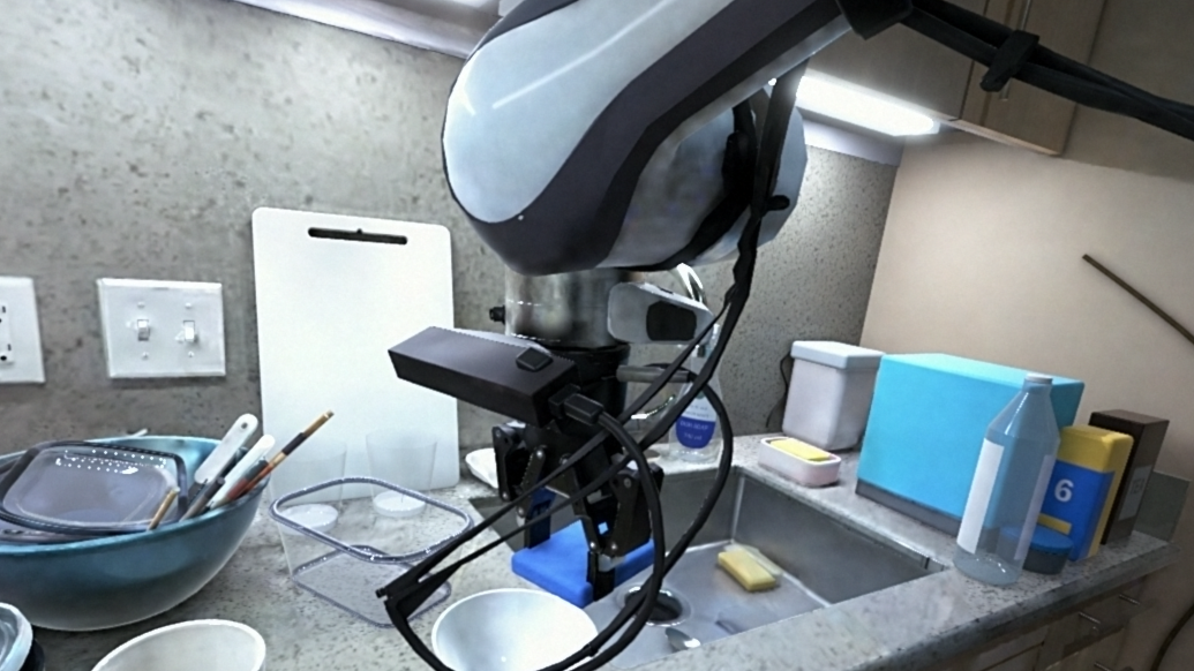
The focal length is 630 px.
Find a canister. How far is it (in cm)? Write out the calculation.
Position in the image: (818, 379)
Edges: (789, 387), (869, 404)
Size in pixels = √((869 - 789)² + (404 - 387)²) = 82 px
Actual size ≈ 16.0 cm
Distance from the camera = focal length × actual size / size in pixels = 630 × 16.0 / 82 = 122.9 cm
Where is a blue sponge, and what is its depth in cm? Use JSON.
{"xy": [555, 572], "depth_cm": 43.8}
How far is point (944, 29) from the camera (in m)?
0.177
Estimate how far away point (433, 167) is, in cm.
86.8
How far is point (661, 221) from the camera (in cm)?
25.6
